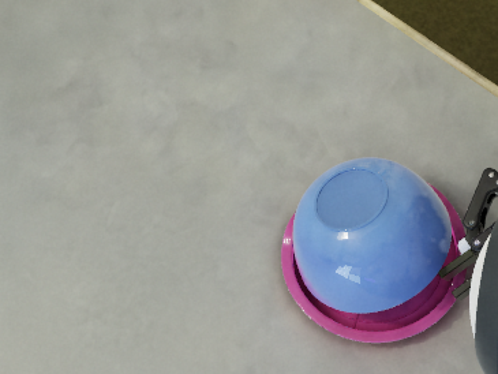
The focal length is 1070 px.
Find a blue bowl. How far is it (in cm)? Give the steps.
Position in the image: (367, 232)
Edge pixels: (298, 269), (439, 199)
Size in pixels = sqrt((439 - 298)**2 + (269 - 199)**2) = 157 px
Real size ~ 14.2 cm
Distance from the camera = focal length * real size / size in pixels = 1070 * 14.2 / 157 = 96.8 cm
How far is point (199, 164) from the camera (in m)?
1.077
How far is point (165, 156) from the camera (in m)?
1.082
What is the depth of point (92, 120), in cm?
110.2
